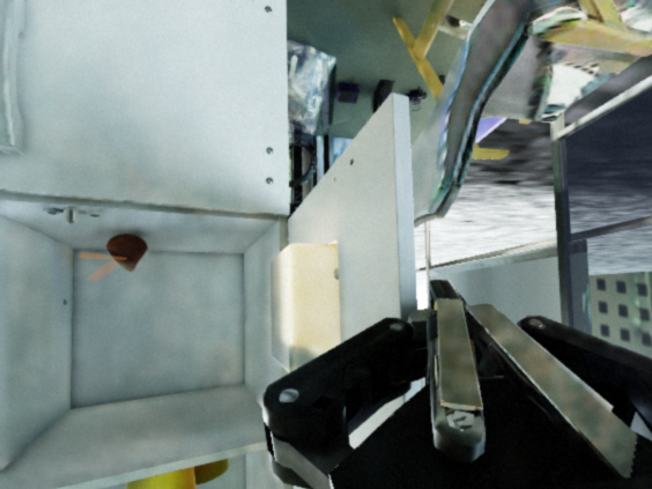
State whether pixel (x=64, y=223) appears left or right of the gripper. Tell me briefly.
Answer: Pixel (x=64, y=223)? left.
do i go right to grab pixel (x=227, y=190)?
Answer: No
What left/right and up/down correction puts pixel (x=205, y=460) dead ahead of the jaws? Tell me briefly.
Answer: About 195 mm left and 210 mm down.
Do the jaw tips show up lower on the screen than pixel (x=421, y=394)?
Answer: No.
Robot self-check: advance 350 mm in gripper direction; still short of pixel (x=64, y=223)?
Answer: No
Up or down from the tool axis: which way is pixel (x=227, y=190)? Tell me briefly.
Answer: You'd move up.
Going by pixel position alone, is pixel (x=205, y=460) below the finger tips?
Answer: Yes.
